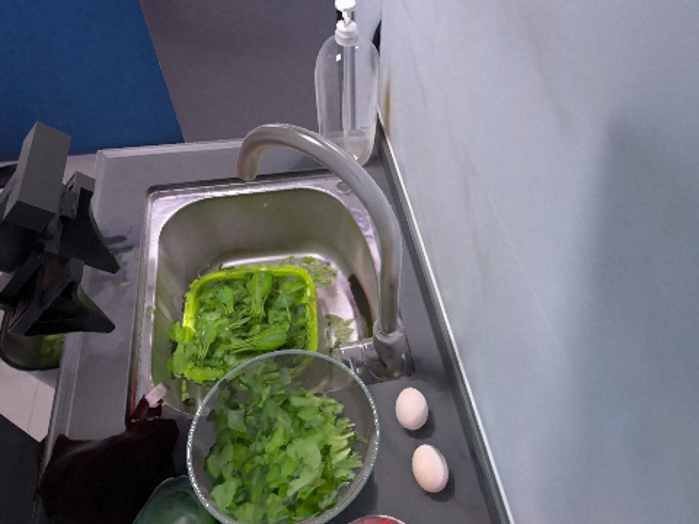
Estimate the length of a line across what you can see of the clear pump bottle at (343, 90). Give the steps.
Actual size ≈ 10.6 cm
Edge pixels: (316, 89), (378, 93)
Size in the image = √((378 − 316)² + (93 − 89)²) = 62 px
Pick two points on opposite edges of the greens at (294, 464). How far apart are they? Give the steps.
Actual size ≈ 17.6 cm
Edge pixels: (209, 412), (342, 494)
Size in the image = √((342 − 209)² + (494 − 412)²) = 156 px
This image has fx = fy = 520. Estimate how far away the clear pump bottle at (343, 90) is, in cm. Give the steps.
Depth = focal length × actual size ÷ size in the image = 520 × 10.6 ÷ 62 = 88.9 cm
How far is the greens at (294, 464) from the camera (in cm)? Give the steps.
Depth = focal length × actual size ÷ size in the image = 520 × 17.6 ÷ 156 = 58.7 cm
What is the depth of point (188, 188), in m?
0.951
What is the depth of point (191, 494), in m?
0.574
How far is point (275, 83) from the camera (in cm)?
177.1
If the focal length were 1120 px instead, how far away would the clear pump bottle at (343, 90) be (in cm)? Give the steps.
Depth = focal length × actual size ÷ size in the image = 1120 × 10.6 ÷ 62 = 191.5 cm
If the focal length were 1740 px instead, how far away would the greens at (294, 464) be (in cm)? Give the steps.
Depth = focal length × actual size ÷ size in the image = 1740 × 17.6 ÷ 156 = 196.3 cm
